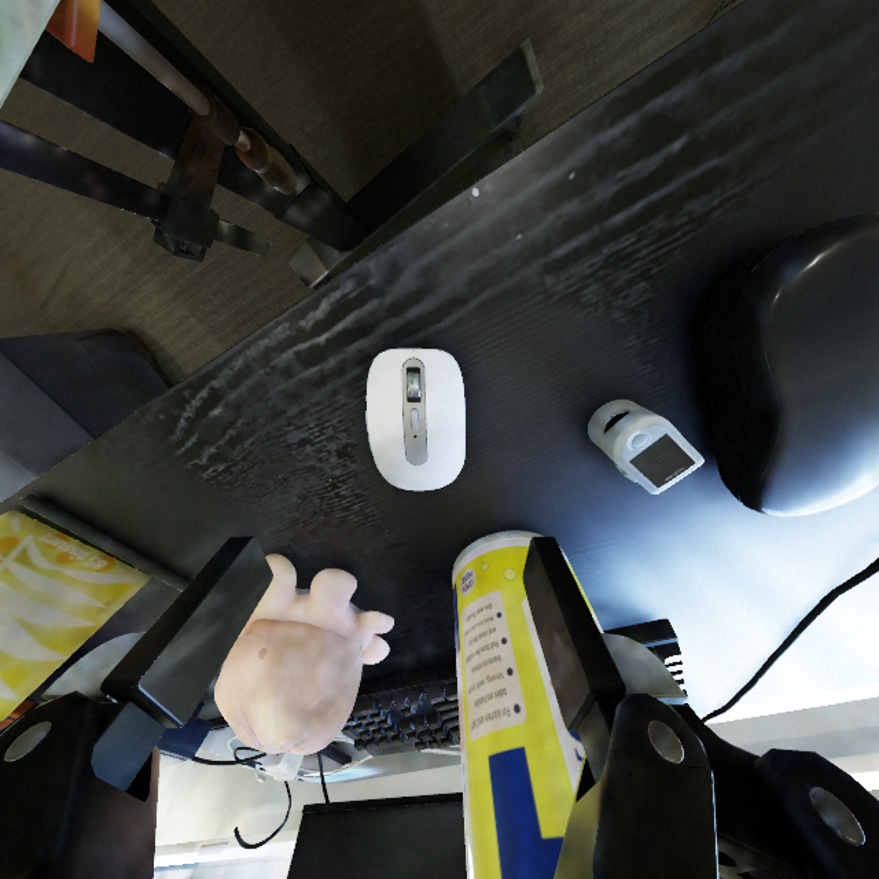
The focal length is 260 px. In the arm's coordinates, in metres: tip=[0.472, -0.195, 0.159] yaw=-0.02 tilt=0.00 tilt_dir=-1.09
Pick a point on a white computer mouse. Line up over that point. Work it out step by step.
White computer mouse: pixel (420, 407)
Where the gripper would land: (413, 448)
Error right in the picture ≈ 0.005 m
Error up in the picture ≈ 0.023 m
Picture right, in the arm's axes = (cos(yaw), sin(yaw)) = (cos(-0.02), sin(-0.02)) = (1.000, -0.020)
Picture up, in the arm's axes = (-sin(yaw), cos(yaw)) = (0.020, 1.000)
Move = error right × picture right + error up × picture up = 0.005 × (1.000, -0.020) + 0.023 × (0.020, 1.000) = (0.005, 0.023) m
Goal = tip + move = (0.472, -0.195) + (0.005, 0.023) = (0.477, -0.172) m
Distance to move = √(0.005² + 0.023²) = 0.024 m
Lined up to begin with (within 0.02 m)? 0.024 ≥ 0.02, so no
